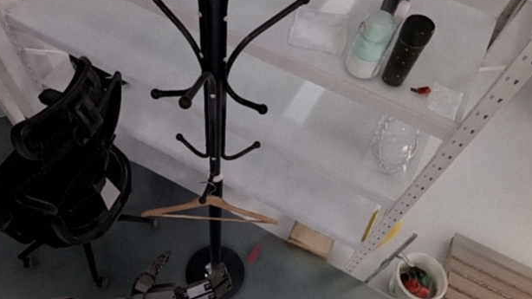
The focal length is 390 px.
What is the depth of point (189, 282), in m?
2.019
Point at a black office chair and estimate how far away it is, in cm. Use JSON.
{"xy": [55, 159], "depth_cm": 115.8}
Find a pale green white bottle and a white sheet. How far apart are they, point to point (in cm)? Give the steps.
Pale green white bottle: pixel (375, 47), depth ~ 109.1 cm
White sheet: pixel (321, 24), depth ~ 129.0 cm
Offset in the image plane ~ 19.0 cm
Depth offset = 129.0 - 109.1 = 19.9 cm
Distance = sqrt(offset in the image plane**2 + depth offset**2) = sqrt(19.0**2 + 19.9**2) = 27.5 cm
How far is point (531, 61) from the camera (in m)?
0.883
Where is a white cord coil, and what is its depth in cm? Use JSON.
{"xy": [392, 137], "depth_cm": 161.3}
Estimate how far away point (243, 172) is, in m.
2.009
